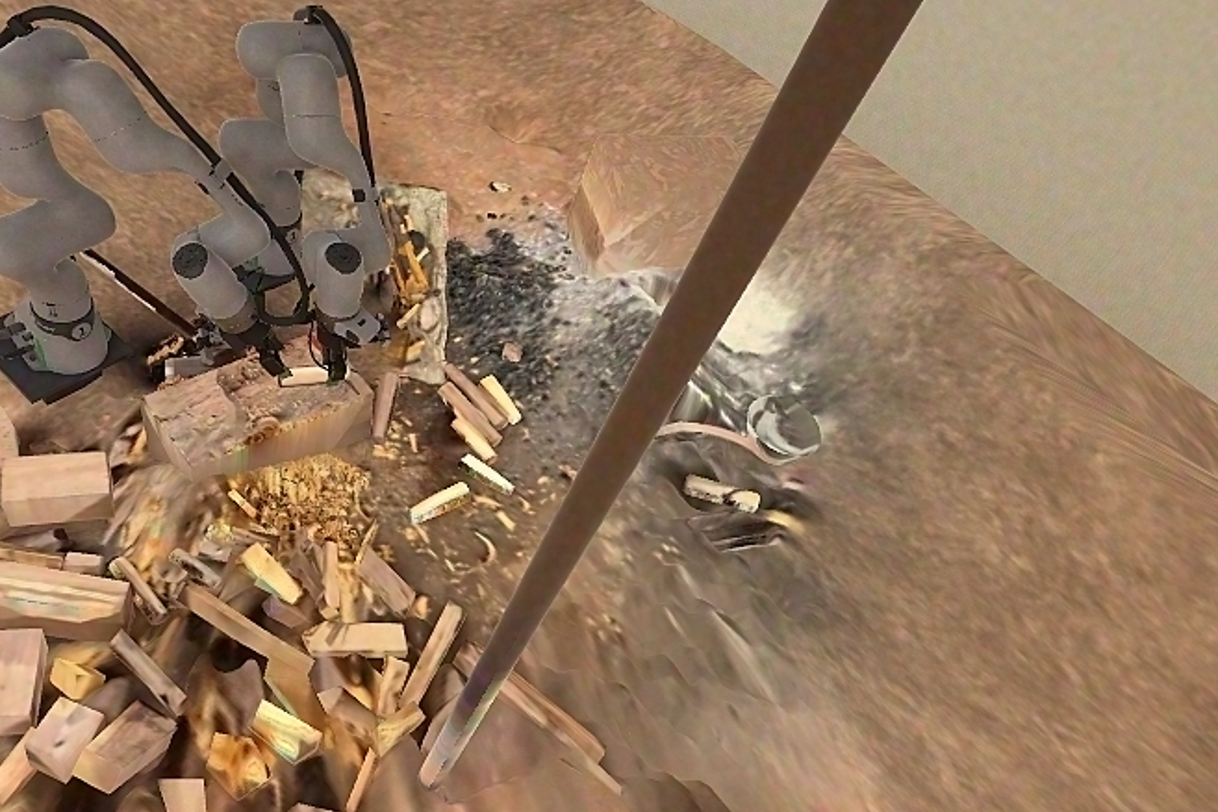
The brown wood block near x=62, y=479 is approximately 0.14m in width.
